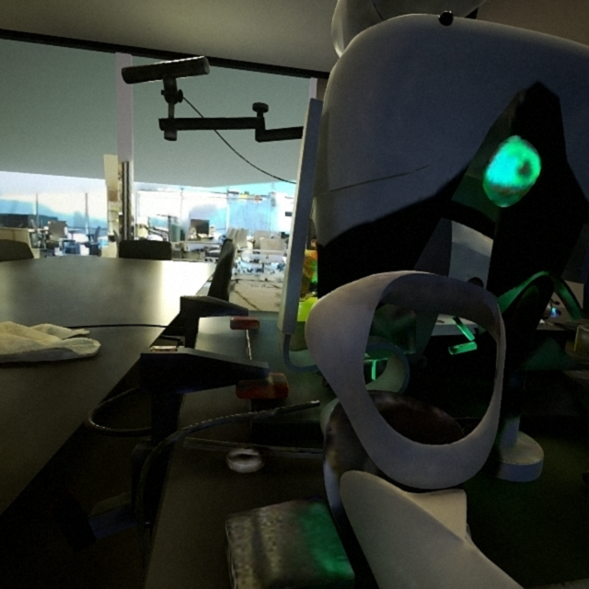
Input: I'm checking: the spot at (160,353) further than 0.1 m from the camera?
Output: Yep
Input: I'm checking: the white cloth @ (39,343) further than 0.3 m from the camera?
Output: Yep
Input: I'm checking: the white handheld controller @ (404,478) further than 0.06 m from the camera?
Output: Yep
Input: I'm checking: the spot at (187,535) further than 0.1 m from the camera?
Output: Yep
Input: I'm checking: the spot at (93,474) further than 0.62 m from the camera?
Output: Yep
